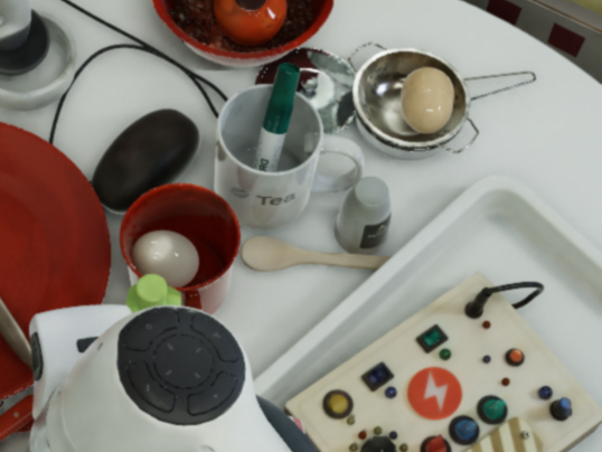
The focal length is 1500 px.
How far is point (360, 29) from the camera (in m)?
1.337
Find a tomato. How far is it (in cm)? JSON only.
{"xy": [260, 17], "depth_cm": 127.2}
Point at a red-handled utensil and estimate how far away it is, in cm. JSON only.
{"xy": [6, 423], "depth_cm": 112.5}
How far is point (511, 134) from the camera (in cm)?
129.1
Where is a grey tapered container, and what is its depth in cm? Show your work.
Location: (358, 213)
Edge pixels: (339, 212), (390, 218)
Apparent size = sqrt((390 - 339)^2 + (218 - 212)^2) = 51 px
Actual size: about 4.2 cm
Depth = focal length * actual size / apparent size = 1500 * 4.2 / 51 = 123.5 cm
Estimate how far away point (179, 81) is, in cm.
130.1
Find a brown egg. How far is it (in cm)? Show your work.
Location: (438, 97)
Edge pixels: (427, 67), (427, 133)
Apparent size = 133 - 67 = 66 px
Actual size: about 5.8 cm
Depth = focal length * actual size / apparent size = 1500 * 5.8 / 66 = 131.8 cm
